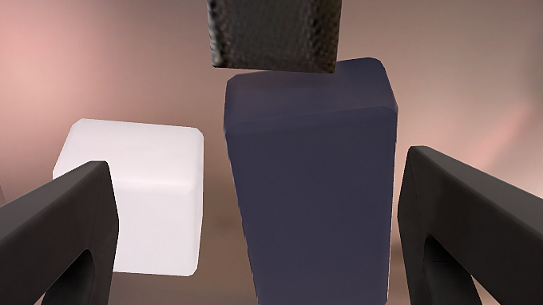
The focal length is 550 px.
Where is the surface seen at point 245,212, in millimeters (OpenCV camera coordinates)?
(-8, 18, 165)

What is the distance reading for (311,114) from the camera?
0.144 m

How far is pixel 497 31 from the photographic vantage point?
159 millimetres

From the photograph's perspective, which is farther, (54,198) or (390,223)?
(390,223)

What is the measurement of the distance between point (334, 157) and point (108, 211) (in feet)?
0.252

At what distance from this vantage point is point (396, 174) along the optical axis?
0.634ft

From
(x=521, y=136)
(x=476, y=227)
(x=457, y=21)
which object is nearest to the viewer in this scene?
(x=476, y=227)

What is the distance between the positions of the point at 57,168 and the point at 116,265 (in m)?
0.039

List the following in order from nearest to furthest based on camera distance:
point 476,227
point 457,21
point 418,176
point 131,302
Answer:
1. point 476,227
2. point 418,176
3. point 457,21
4. point 131,302

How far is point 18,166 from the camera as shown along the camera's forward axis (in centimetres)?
18.7

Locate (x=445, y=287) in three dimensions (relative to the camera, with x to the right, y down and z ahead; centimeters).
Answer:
(2.4, 1.8, 7.6)

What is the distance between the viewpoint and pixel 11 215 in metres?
0.061

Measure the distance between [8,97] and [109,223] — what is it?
0.102 meters

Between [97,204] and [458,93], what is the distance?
12.6 cm

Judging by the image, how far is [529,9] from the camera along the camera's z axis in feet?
0.507

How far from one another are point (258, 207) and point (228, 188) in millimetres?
35

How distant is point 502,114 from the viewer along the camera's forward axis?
178 mm

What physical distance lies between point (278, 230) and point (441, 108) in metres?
0.064

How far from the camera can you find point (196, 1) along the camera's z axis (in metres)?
0.151

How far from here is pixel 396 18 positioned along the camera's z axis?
0.155 metres

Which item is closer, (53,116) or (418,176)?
(418,176)

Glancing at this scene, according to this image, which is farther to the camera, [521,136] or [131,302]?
[131,302]

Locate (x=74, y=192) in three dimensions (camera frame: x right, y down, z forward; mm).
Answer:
(-26, 5, 71)
